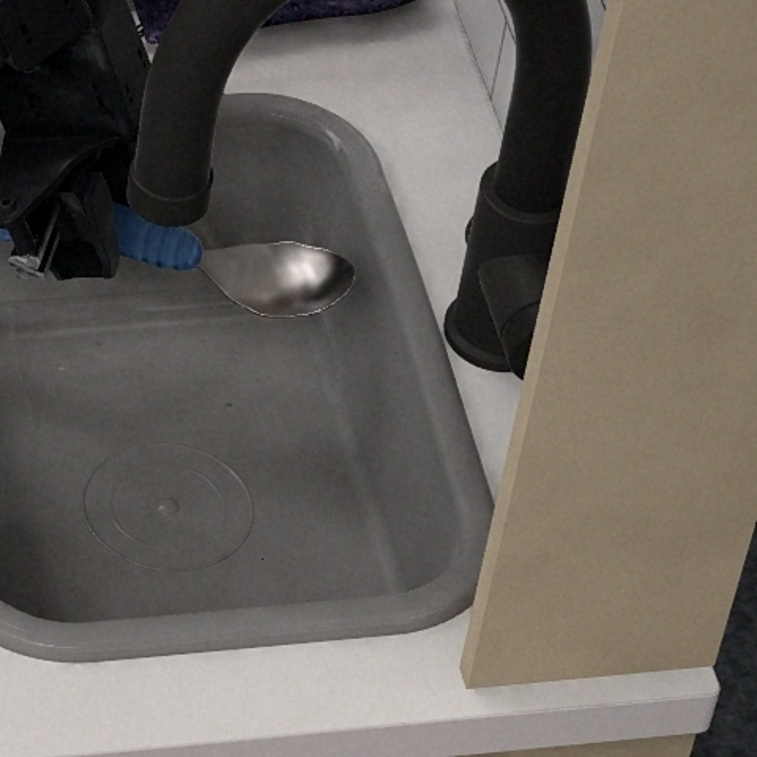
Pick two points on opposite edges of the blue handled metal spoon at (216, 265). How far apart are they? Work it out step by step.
Physical size ≈ 7.8 cm
Edge pixels: (118, 244), (348, 294)
Apparent size = √((348 − 118)² + (294 − 244)²) = 235 px
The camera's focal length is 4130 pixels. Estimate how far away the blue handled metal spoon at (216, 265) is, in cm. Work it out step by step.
Depth = focal length × physical size / apparent size = 4130 × 7.8 / 235 = 137.1 cm
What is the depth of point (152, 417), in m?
1.415
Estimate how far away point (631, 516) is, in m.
1.214
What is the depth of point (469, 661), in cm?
125.2
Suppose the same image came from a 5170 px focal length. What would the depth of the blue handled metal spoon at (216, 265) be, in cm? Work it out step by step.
Depth = focal length × physical size / apparent size = 5170 × 7.8 / 235 = 171.6 cm
